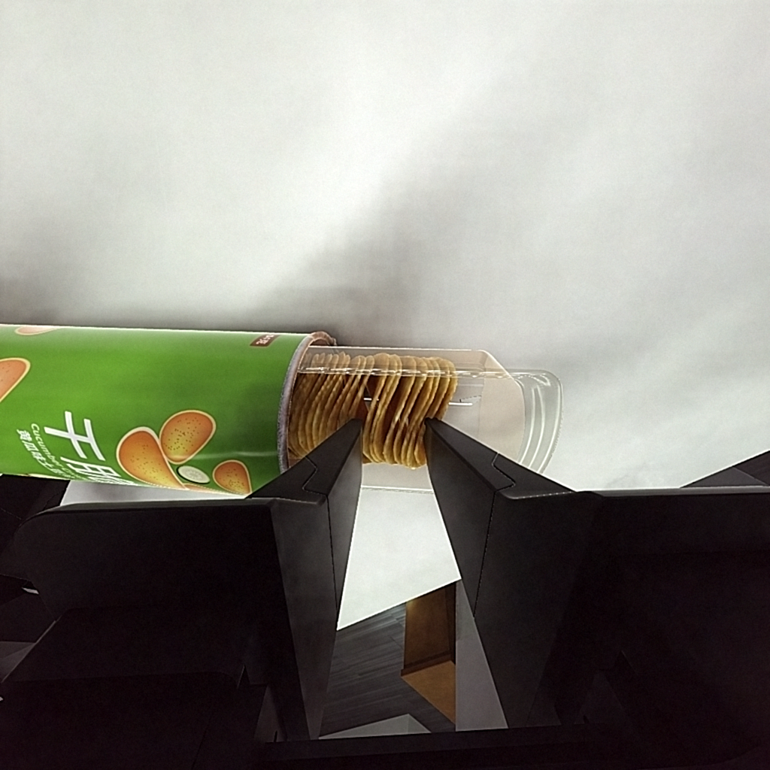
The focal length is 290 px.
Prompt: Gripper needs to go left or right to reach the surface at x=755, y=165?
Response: Right.

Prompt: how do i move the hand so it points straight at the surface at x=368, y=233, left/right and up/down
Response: Left by 0.8 cm, up by 7.1 cm.

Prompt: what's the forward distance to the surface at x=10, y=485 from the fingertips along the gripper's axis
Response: 3.3 cm.

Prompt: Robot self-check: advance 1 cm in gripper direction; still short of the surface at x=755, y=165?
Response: Yes.

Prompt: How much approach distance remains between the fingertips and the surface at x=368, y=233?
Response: 4.8 cm.

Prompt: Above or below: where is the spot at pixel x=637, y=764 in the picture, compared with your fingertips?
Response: Below.

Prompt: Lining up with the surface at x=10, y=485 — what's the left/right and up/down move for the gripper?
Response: Left by 19.1 cm, down by 4.6 cm.

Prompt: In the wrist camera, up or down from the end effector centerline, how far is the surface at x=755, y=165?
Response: Up by 9.1 cm.

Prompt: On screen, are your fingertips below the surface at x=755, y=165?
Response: Yes.

